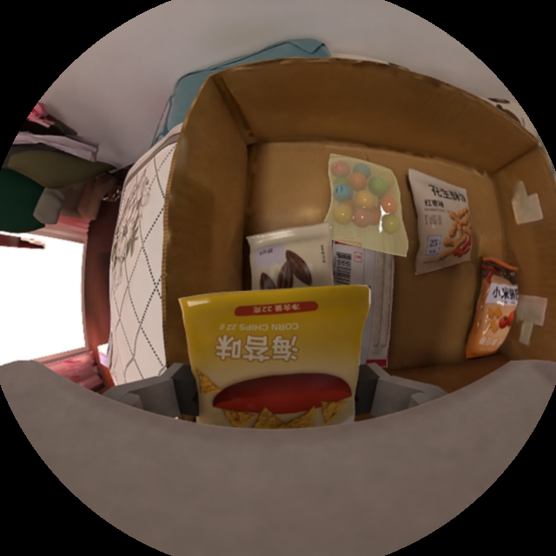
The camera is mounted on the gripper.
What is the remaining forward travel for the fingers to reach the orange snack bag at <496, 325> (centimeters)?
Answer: Around 3.4 centimeters to go.
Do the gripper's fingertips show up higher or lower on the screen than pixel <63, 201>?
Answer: The gripper's fingertips are lower in the photo.
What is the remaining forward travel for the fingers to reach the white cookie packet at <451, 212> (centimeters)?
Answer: Around 5.2 centimeters to go.
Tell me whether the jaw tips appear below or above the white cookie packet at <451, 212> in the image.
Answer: In the image, the jaw tips are below the white cookie packet at <451, 212>.
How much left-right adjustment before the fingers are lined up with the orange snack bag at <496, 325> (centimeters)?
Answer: Should be 23.5 centimeters to the right.
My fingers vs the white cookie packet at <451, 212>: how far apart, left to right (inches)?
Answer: Probably 6.5 inches to the right.
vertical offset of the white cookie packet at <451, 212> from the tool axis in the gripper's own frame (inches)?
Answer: Move 4.2 inches up.
